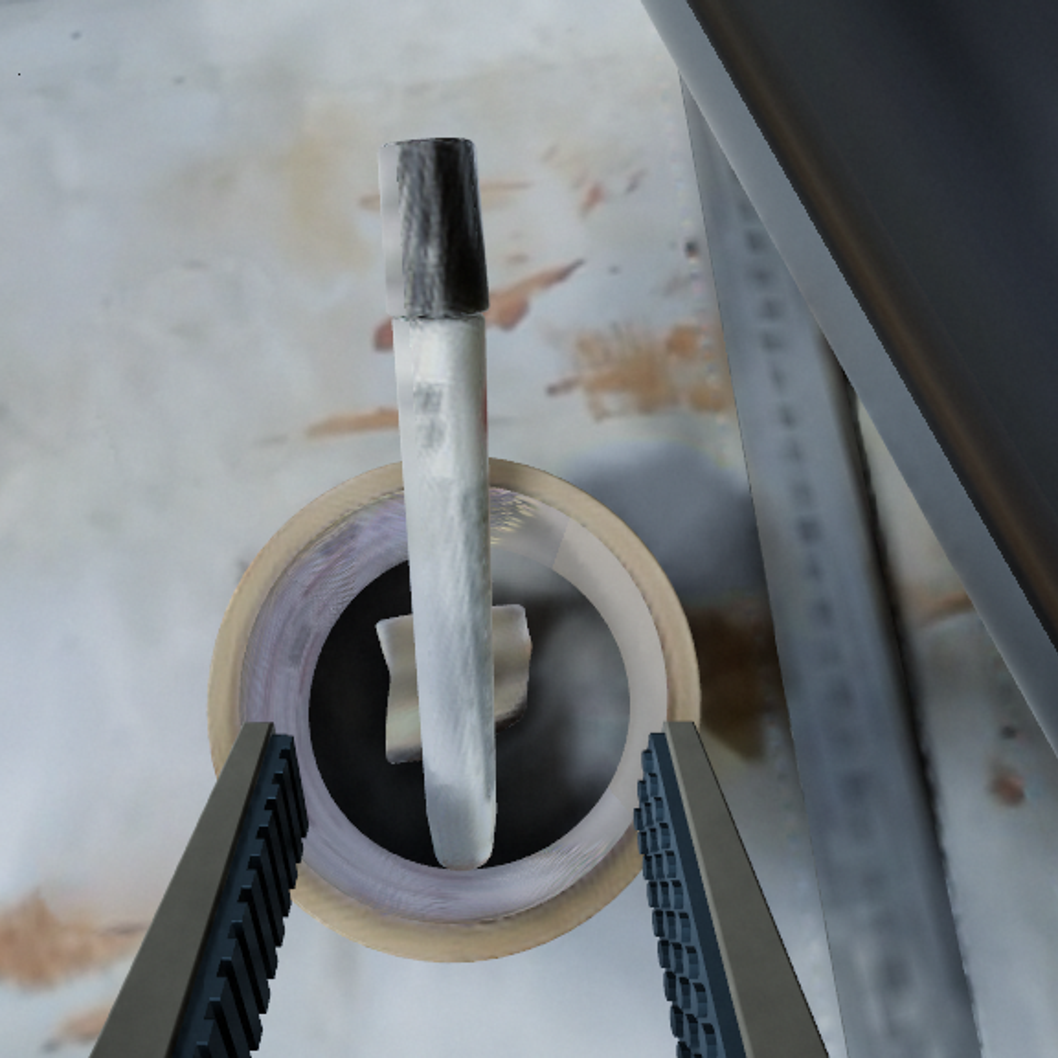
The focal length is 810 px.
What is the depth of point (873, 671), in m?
0.186
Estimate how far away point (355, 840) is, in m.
0.173
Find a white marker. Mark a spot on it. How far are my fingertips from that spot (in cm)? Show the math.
Where the fingertips would meet: pixel (469, 765), depth ≈ 12.0 cm
White marker: pixel (458, 667), depth ≈ 15.0 cm
Ahead = object depth - fingertip depth = 15.0 - 12.0 = 3.0 cm
Right of the fingertips ≈ -0.3 cm
Down from the fingertips ≈ -0.9 cm
Straight-line distance = sqrt(ahead^2 + right^2 + down^2) = sqrt(3.0^2 + (-0.3)^2 + (-0.9)^2) = 3.1 cm
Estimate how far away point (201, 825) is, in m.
0.098
